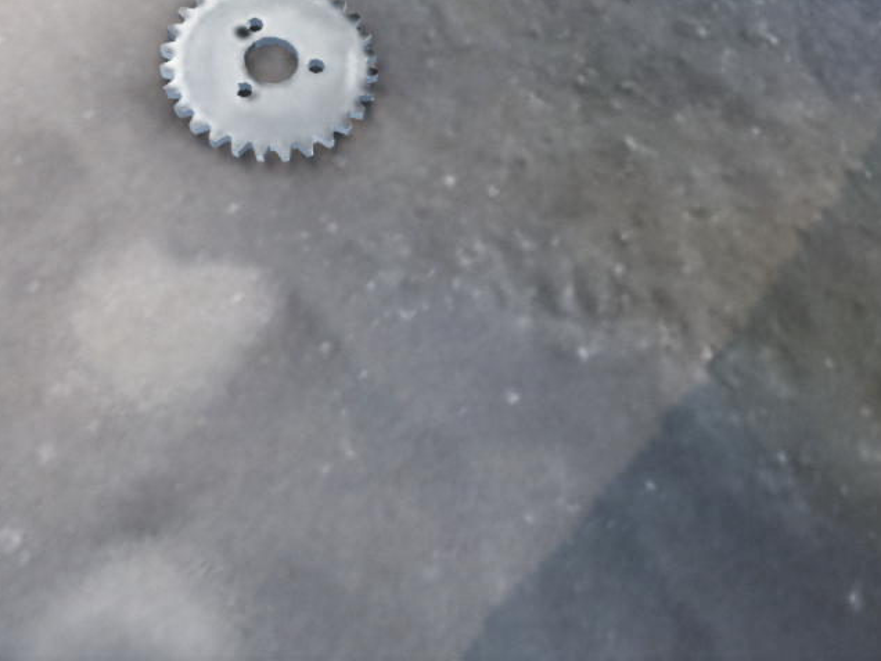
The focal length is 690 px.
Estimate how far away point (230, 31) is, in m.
0.21
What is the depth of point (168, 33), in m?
0.20
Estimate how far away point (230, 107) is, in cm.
19.9
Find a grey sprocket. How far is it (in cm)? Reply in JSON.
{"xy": [313, 108], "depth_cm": 20.3}
